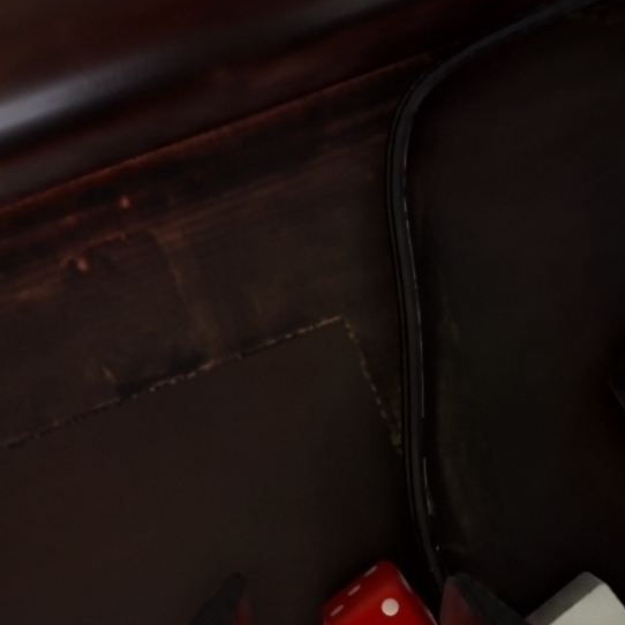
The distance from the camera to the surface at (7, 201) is 14.5 centimetres.
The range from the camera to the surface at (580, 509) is 14.2 centimetres.
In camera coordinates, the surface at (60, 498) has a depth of 14.2 centimetres.
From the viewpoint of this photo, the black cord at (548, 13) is 12.6 centimetres away.
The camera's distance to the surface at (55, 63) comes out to 12.6 centimetres.
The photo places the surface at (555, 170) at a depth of 14.7 centimetres.
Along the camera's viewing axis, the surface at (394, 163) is 14.2 centimetres out.
